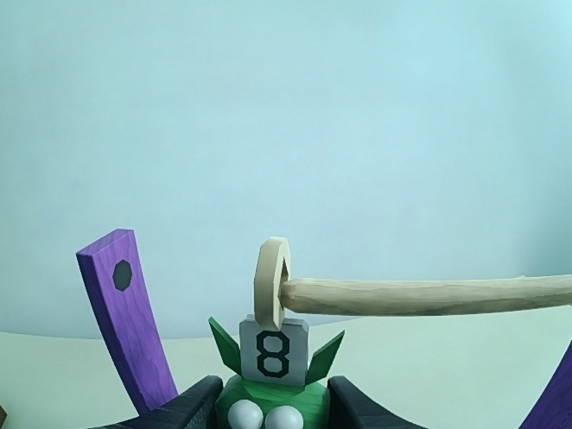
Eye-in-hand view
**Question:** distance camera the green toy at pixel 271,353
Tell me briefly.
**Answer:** About 3.3 in.

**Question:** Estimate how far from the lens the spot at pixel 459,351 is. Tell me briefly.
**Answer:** Somewhere near 9.8 in.

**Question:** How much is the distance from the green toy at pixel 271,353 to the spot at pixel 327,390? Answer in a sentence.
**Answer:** I'd say 1.1 in.

